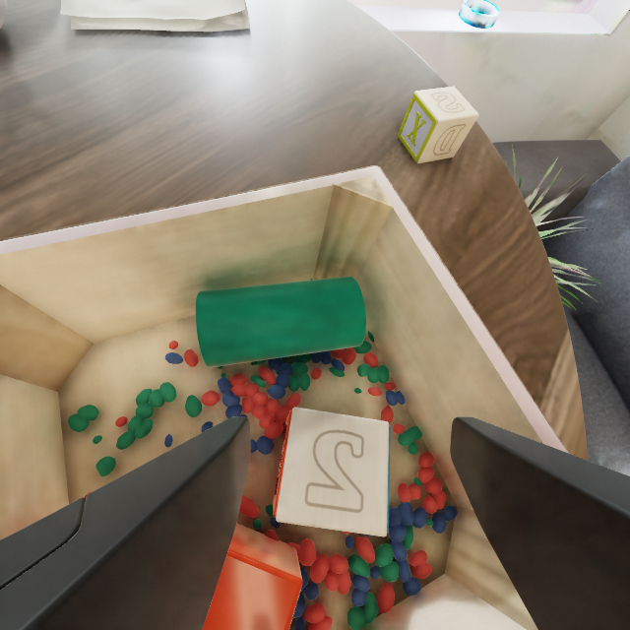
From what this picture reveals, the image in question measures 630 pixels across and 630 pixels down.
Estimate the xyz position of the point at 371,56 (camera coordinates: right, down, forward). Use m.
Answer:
(0.046, -0.210, 0.246)

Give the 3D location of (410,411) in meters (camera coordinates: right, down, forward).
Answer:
(0.039, 0.039, 0.123)

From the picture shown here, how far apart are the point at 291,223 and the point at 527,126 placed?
4.482ft

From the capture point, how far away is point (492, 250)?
17.5 centimetres

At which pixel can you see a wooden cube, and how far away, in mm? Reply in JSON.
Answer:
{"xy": [430, 112], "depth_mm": 174}

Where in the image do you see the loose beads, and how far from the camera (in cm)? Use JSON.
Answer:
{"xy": [385, 597], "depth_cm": 9.6}

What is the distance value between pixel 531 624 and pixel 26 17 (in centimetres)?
40.4

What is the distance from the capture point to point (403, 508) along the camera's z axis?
0.352ft

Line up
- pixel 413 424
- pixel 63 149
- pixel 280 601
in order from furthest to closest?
pixel 63 149 → pixel 413 424 → pixel 280 601

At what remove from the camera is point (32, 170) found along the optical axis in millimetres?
159

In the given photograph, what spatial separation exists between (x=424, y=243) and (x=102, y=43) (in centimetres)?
27.4

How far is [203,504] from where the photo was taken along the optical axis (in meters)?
0.045

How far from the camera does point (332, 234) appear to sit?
0.374 ft

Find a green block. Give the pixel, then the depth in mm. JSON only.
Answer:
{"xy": [289, 333], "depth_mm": 106}

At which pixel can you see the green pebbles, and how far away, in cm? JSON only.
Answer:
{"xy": [82, 417], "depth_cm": 10.7}

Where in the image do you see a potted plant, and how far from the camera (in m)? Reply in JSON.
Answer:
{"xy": [545, 211], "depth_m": 0.733}

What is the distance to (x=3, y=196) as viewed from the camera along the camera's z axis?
0.494 feet

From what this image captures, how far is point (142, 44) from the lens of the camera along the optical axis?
21.6cm

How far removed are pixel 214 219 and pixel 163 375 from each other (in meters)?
0.067

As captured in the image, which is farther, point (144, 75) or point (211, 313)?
point (144, 75)

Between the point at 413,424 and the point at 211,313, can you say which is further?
the point at 413,424

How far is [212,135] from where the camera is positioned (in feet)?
0.611
